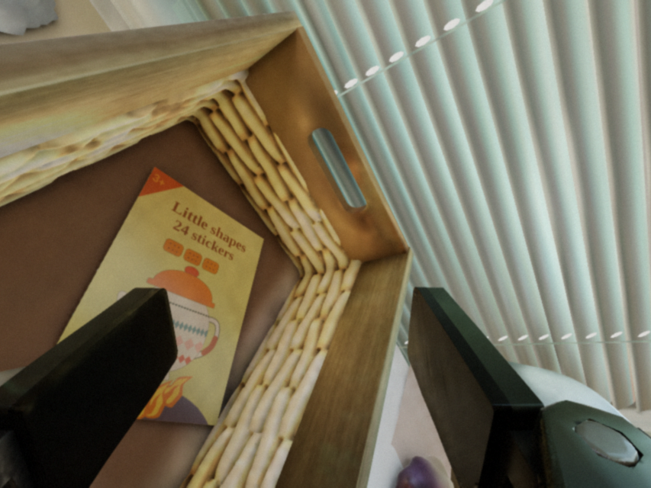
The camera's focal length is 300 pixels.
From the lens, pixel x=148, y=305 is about 66 millimeters away.
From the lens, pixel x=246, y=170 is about 250 millimeters away.
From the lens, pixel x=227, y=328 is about 222 millimeters away.
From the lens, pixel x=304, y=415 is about 173 millimeters away.
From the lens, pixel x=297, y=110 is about 204 millimeters away.
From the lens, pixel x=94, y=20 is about 260 millimeters away.
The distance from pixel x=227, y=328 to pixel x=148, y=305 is 167 millimeters.
